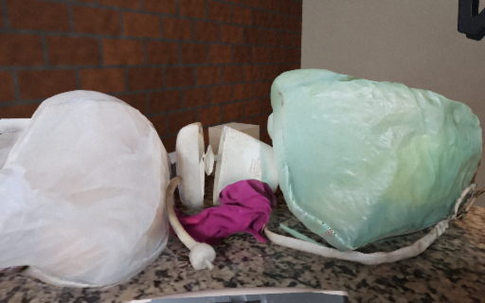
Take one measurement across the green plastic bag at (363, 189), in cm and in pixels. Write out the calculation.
Real span ≈ 18.8 cm
Opposite edges: (353, 249), (383, 81)
Span in pixels = √((383 − 353)² + (249 − 81)²) = 171 px
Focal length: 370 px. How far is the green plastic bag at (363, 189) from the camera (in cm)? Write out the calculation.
Distance from the camera = focal length × real span / span in pixels = 370 × 18.8 / 171 = 40.7 cm
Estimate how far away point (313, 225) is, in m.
0.441
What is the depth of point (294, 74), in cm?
45.7
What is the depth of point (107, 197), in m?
0.318
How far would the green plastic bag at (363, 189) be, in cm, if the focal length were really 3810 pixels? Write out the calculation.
Distance from the camera = focal length × real span / span in pixels = 3810 × 18.8 / 171 = 418.9 cm
